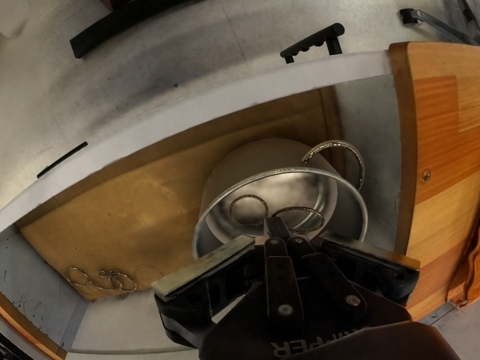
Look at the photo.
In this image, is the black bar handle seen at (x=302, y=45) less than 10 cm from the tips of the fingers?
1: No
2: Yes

1: No

